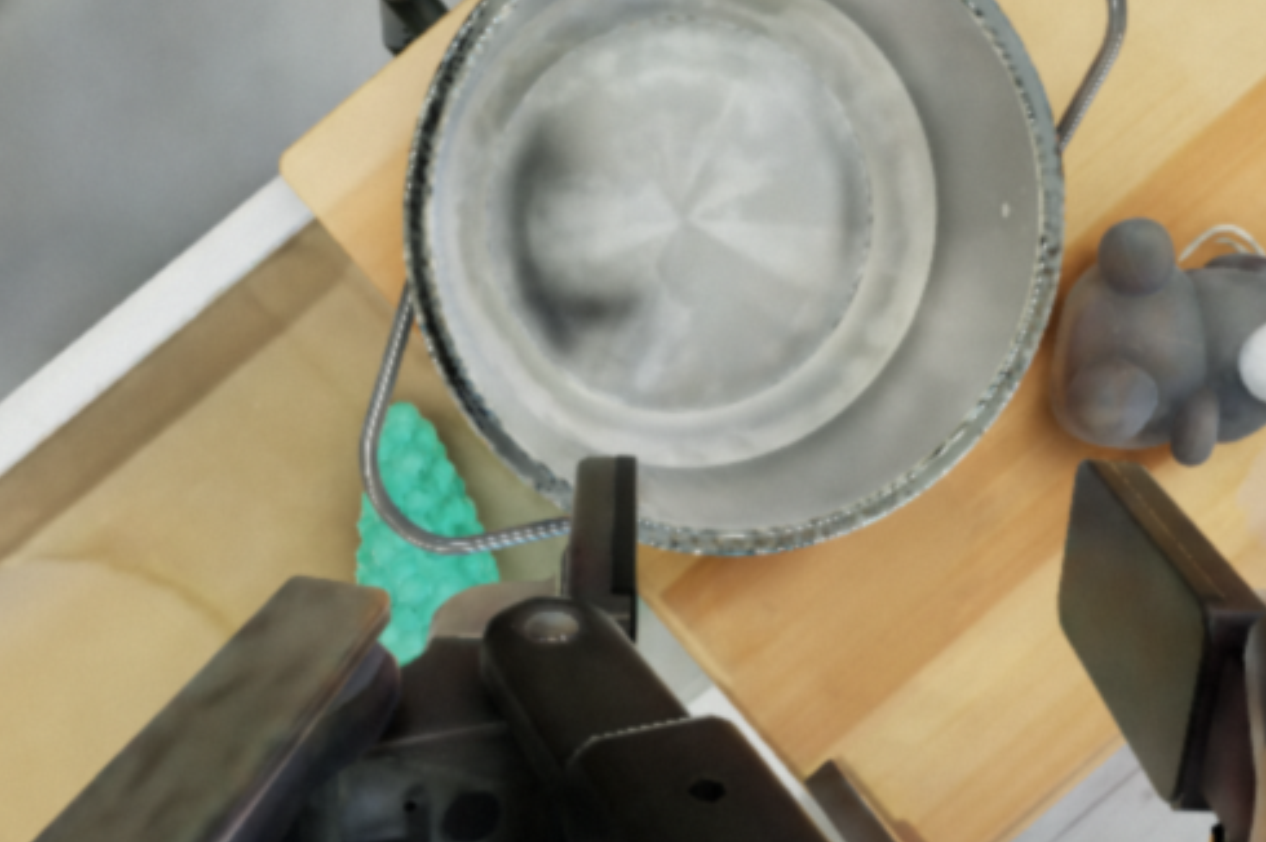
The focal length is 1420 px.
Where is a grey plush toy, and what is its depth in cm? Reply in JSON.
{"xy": [1182, 383], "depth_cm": 32.1}
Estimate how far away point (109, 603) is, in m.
0.413
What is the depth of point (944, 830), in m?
0.359
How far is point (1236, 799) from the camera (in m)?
0.124
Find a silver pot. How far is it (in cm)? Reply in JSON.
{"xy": [711, 89], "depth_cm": 32.6}
